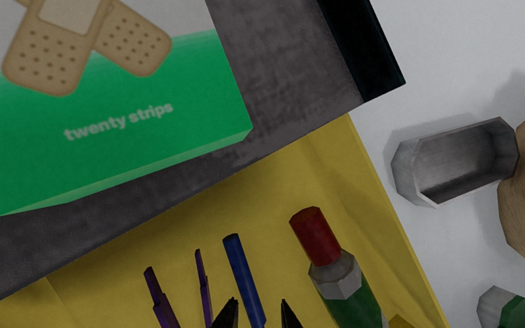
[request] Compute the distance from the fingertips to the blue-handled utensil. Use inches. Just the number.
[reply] 1.3
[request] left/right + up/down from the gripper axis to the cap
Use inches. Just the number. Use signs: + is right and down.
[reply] [+1.6, -1.1]
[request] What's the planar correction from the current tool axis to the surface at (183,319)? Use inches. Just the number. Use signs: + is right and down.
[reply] [-2.0, +1.1]
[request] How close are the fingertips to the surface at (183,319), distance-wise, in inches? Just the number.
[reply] 2.2
